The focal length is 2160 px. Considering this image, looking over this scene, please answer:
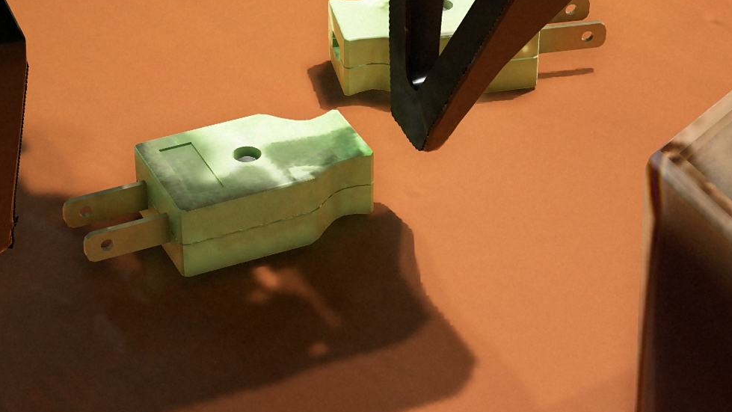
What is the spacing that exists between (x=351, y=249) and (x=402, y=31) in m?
0.045

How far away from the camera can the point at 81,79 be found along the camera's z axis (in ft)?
1.609

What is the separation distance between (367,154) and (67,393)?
0.264 ft

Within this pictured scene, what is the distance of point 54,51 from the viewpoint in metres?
0.501

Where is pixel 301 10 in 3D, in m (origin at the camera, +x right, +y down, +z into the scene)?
(-0.015, -0.047, 0.517)

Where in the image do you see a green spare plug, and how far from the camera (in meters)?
[318,170], 0.430 meters

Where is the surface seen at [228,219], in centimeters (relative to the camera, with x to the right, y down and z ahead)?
(-2.7, 0.3, 42.3)

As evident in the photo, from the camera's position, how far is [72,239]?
1.439 feet

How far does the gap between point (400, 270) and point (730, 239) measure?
0.322 ft

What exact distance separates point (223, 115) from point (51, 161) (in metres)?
0.040

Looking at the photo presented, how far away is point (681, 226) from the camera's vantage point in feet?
1.181

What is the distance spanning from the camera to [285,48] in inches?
19.77

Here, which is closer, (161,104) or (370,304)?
(370,304)

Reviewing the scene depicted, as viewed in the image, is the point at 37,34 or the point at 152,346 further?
the point at 37,34

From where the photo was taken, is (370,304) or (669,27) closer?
(370,304)

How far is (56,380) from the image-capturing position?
1.317 feet

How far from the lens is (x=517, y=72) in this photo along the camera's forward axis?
1.585 ft

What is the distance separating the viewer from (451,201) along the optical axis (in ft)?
1.477
